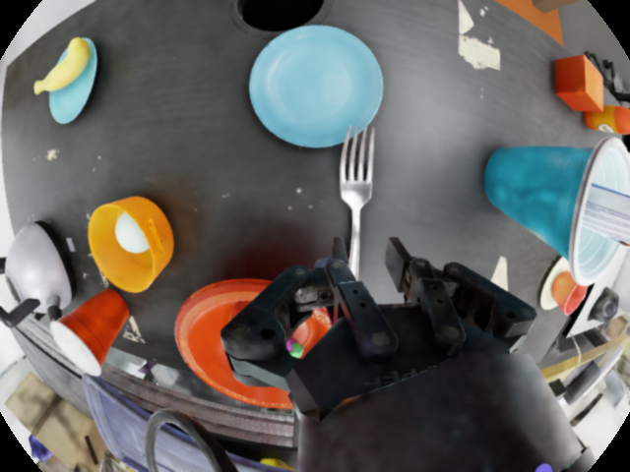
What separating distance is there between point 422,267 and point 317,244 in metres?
0.11

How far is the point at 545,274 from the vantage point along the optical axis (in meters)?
0.23

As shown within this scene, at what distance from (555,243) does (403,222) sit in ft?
0.42

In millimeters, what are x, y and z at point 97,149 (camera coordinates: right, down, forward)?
(-226, -90, 178)

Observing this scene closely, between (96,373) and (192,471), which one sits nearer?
(96,373)

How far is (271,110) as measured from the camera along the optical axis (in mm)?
168

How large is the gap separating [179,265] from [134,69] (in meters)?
0.20

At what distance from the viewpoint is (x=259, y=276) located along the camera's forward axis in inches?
8.95

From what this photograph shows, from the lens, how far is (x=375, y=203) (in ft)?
0.66

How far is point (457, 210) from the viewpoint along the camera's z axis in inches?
7.95

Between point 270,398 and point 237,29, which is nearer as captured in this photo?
point 237,29

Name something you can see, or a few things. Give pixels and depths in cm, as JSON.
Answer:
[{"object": "red-pink mug", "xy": [562, 295], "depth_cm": 20.4}, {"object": "silver kettle", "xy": [47, 275], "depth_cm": 18.2}, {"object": "light blue plate", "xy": [338, 89], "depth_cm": 16.5}, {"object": "silver utensil", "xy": [349, 196], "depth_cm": 19.6}, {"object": "teal cup", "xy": [552, 215], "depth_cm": 10.4}]

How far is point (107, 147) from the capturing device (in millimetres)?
178

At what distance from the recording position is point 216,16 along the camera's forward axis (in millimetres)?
140

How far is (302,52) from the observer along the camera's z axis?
0.503 ft

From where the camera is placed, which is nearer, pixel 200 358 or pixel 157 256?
pixel 157 256

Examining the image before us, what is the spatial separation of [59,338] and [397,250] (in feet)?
1.20

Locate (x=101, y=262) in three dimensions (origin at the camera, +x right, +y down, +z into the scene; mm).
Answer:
(-211, 26, 182)
